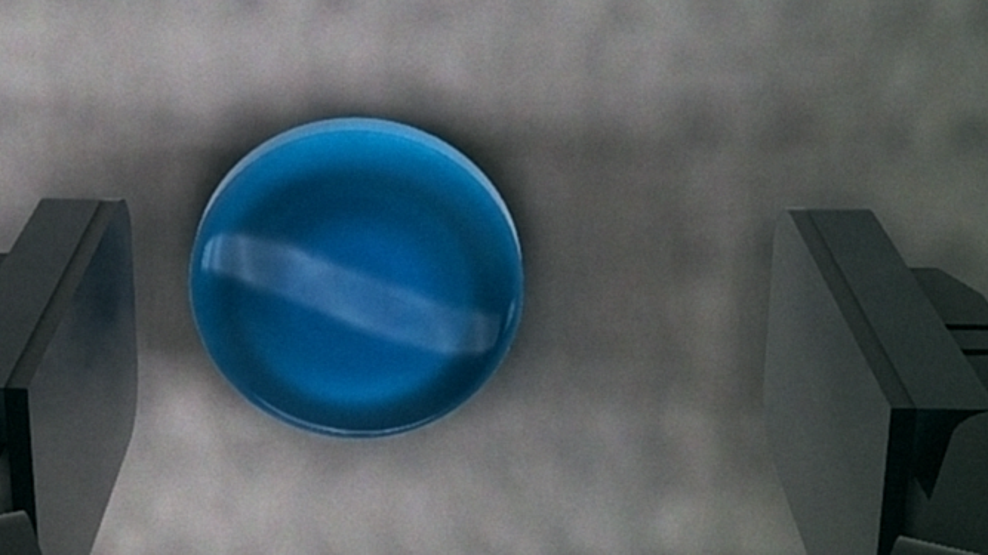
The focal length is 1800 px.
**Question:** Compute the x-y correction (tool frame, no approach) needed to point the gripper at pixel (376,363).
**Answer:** Left by 0.6 centimetres, then down by 0.8 centimetres.

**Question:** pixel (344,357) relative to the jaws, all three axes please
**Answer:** Left by 0.9 centimetres, then down by 0.8 centimetres, then forward by 0.8 centimetres.

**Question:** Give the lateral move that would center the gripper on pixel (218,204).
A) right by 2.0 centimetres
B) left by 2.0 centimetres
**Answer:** B) left by 2.0 centimetres

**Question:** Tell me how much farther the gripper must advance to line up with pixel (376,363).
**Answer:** 0.8 centimetres.

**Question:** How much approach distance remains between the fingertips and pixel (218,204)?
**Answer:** 1.0 centimetres.

